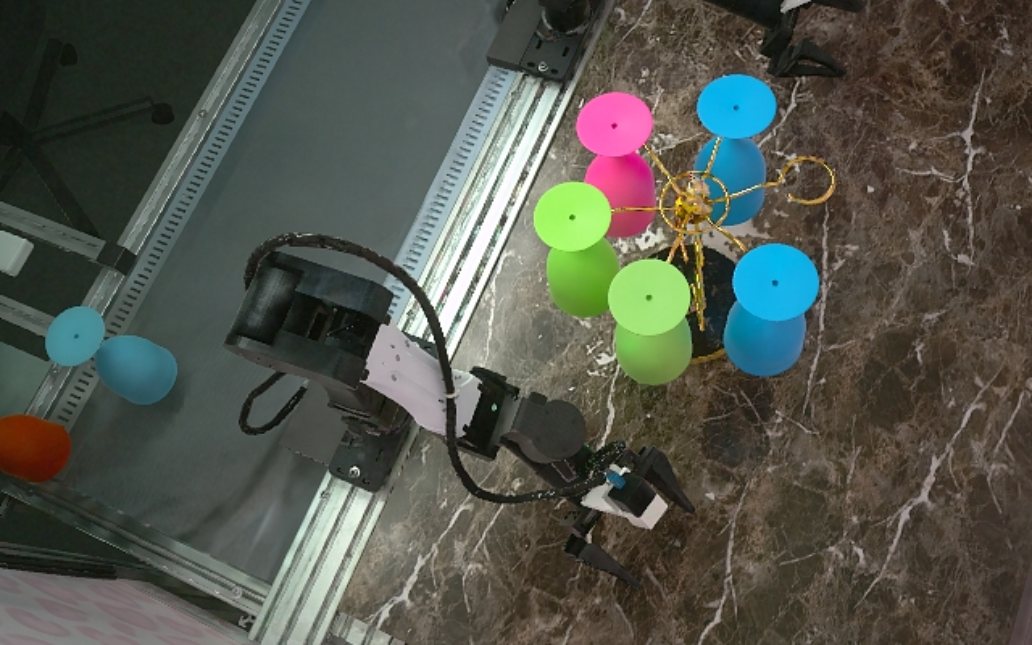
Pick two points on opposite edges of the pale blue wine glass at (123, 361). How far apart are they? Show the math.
True size ≈ 17.9 cm
Edges: (51, 324), (172, 386)
Size in pixels = √((172 − 51)² + (386 − 324)²) = 136 px
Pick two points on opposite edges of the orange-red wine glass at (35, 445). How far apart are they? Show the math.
True size ≈ 8.7 cm
Edges: (35, 418), (35, 482)
Size in pixels = 482 − 418 = 64 px
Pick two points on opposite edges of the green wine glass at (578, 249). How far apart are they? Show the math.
True size ≈ 6.6 cm
Edges: (548, 254), (610, 244)
Size in pixels = √((610 − 548)² + (254 − 244)²) = 63 px
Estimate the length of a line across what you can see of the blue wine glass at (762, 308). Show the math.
True size ≈ 6.9 cm
Edges: (734, 304), (804, 315)
Size in pixels = √((804 − 734)² + (315 − 304)²) = 71 px
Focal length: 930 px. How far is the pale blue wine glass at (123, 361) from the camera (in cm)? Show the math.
Distance from the camera = focal length × true size ÷ size in pixels = 930 × 17.9 ÷ 136 = 122.4 cm
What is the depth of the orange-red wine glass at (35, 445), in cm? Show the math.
Distance from the camera = focal length × true size ÷ size in pixels = 930 × 8.7 ÷ 64 = 126.4 cm
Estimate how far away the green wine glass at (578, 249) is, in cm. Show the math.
Distance from the camera = focal length × true size ÷ size in pixels = 930 × 6.6 ÷ 63 = 97.4 cm
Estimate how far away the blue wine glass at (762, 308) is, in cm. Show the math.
Distance from the camera = focal length × true size ÷ size in pixels = 930 × 6.9 ÷ 71 = 90.4 cm
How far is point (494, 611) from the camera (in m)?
1.086
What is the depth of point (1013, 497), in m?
1.037
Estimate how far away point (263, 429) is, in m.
1.153
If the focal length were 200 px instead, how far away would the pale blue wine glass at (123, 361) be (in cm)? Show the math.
Distance from the camera = focal length × true size ÷ size in pixels = 200 × 17.9 ÷ 136 = 26.3 cm
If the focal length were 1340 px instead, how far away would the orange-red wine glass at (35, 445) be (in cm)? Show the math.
Distance from the camera = focal length × true size ÷ size in pixels = 1340 × 8.7 ÷ 64 = 182.2 cm
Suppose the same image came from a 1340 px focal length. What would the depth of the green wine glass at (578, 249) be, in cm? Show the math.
Distance from the camera = focal length × true size ÷ size in pixels = 1340 × 6.6 ÷ 63 = 140.4 cm
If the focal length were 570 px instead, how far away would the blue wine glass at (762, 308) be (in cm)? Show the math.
Distance from the camera = focal length × true size ÷ size in pixels = 570 × 6.9 ÷ 71 = 55.4 cm
